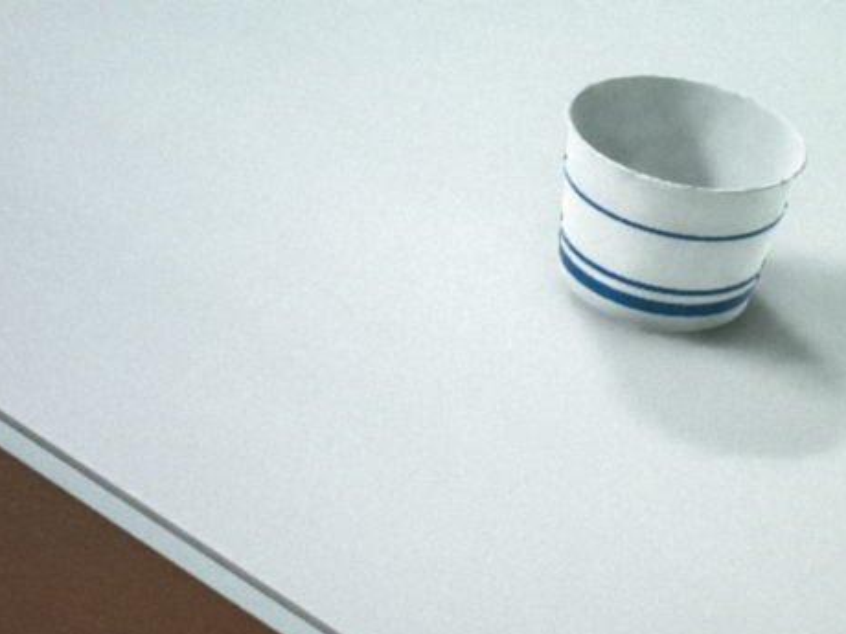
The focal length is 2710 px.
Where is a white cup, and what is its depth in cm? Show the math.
Pixel: (651, 164)
Endpoints: (564, 167), (772, 236)
Size in pixels = sqrt((772 - 564)^2 + (236 - 167)^2) = 219 px
Physical size ≈ 6.6 cm
Distance = focal length * physical size / size in pixels = 2710 * 6.6 / 219 = 81.7 cm
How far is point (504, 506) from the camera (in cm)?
73.1
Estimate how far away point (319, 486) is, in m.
0.724
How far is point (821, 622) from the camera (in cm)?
71.2
